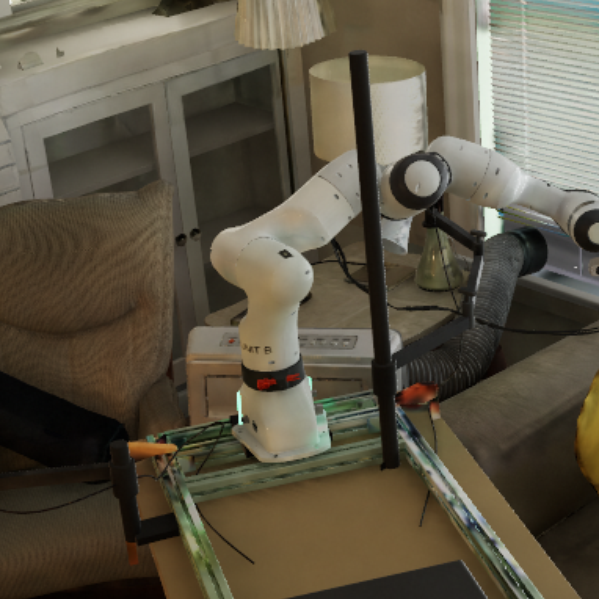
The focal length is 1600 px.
**Question:** Which is further into the scene, pixel (463, 234) or pixel (174, 593)?
**Answer:** pixel (463, 234)

**Question:** Which is further into the scene, pixel (217, 491) or pixel (124, 562)?
**Answer:** pixel (124, 562)

**Question:** Depth of pixel (311, 432) from the viewer, in feet? Roughly is fine.
**Answer:** 10 ft

**Question:** Depth estimate for pixel (192, 450), please. In feet, please. Roughly is fine.
**Answer:** 10 ft

